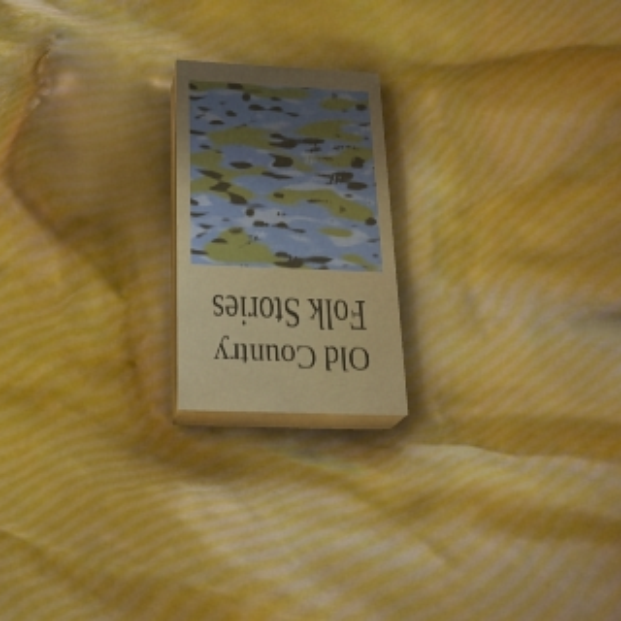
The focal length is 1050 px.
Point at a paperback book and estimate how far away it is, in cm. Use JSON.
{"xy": [259, 251], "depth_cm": 54.4}
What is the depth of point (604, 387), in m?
0.512
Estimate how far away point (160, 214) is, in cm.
57.4
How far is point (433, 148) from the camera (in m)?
0.592
